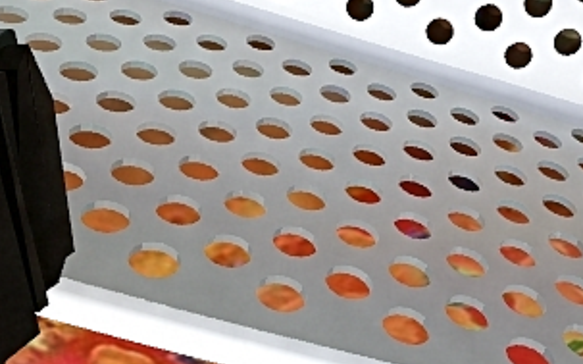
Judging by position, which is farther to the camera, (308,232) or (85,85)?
(85,85)

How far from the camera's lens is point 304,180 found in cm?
17.5

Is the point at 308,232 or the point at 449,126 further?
the point at 449,126

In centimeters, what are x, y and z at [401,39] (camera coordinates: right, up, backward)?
(3.0, 3.9, -22.3)

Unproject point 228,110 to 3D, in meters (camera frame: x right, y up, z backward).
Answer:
(-0.014, 0.016, -0.190)

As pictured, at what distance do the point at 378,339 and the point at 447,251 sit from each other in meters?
0.031

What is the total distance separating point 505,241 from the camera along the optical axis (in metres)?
0.172

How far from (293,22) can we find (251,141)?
0.056 m

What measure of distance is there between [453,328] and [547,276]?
30 millimetres

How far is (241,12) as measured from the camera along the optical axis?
0.741ft

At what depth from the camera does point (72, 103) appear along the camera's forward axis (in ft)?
0.588

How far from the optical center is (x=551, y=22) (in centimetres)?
21.4

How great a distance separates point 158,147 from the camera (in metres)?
0.173

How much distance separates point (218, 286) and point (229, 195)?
0.089ft

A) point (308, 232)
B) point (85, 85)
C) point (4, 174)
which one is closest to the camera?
point (4, 174)

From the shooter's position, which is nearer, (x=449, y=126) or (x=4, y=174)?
(x=4, y=174)

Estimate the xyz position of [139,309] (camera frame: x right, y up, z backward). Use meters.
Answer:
(-0.024, -0.020, -0.137)

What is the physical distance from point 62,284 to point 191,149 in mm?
47

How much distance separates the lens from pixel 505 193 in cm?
18.6

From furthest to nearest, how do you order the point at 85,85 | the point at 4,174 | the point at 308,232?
1. the point at 85,85
2. the point at 308,232
3. the point at 4,174

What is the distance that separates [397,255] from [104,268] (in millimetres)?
55

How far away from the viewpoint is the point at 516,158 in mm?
199

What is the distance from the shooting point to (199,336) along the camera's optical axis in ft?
0.447
